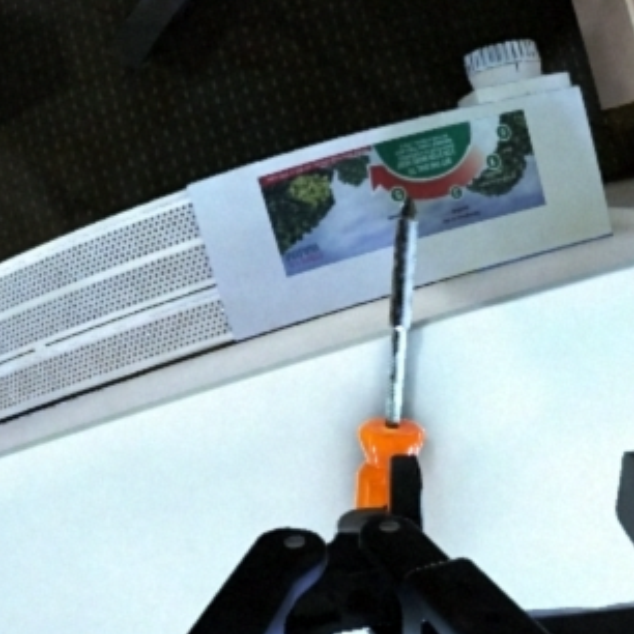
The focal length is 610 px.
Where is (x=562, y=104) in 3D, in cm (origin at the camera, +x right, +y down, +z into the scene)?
(17.9, -16.4, 41.9)

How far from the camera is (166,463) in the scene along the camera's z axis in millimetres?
295

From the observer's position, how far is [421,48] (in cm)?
97.1

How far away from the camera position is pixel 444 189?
43.2cm

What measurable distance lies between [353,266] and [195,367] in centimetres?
13.3

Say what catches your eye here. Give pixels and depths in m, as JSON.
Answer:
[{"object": "orange screwdriver", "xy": [390, 438], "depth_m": 0.262}]

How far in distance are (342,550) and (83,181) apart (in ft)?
3.384

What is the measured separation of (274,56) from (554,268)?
2.491 feet

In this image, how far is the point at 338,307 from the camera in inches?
17.69

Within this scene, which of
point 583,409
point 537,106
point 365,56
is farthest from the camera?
point 365,56

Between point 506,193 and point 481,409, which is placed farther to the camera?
point 506,193

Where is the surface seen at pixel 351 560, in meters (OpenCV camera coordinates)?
(0.006, 0.047, 0.114)

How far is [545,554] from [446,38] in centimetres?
90.6

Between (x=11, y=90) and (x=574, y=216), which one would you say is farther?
(x=11, y=90)

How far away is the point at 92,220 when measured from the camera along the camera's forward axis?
1.028 m

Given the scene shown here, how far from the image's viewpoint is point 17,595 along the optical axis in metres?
0.312

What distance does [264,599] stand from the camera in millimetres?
94

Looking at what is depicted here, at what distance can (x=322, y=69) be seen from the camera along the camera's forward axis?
0.981 m
